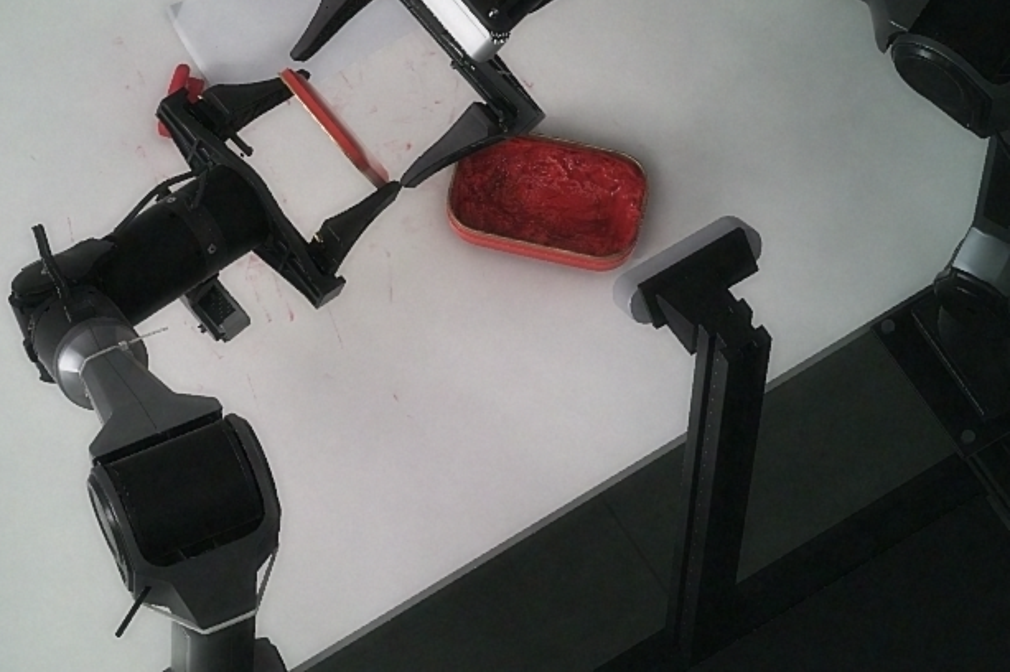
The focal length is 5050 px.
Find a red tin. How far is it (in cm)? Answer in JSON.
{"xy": [526, 173], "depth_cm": 342.6}
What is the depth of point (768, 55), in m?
3.463
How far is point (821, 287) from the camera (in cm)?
339.5
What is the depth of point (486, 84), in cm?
312.4
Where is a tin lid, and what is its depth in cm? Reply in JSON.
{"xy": [325, 114], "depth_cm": 310.7}
